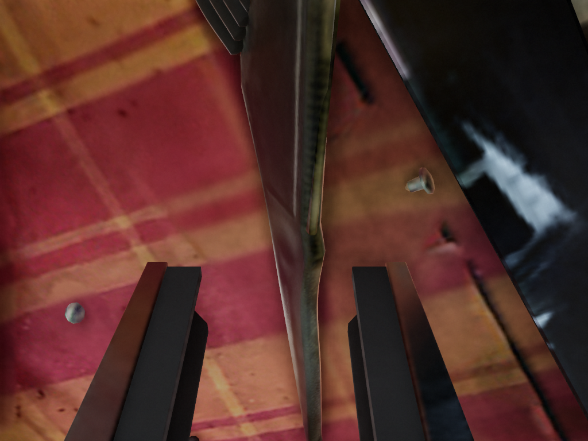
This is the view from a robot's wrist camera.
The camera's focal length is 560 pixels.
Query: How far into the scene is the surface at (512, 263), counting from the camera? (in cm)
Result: 9.9 centimeters
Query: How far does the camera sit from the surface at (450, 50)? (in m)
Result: 0.082 meters
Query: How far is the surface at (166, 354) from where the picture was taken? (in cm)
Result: 10.2 centimeters
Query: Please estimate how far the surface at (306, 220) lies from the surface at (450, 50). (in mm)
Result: 45 millimeters
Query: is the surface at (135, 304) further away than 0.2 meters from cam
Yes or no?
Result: no
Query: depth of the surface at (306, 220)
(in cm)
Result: 11.3 centimeters
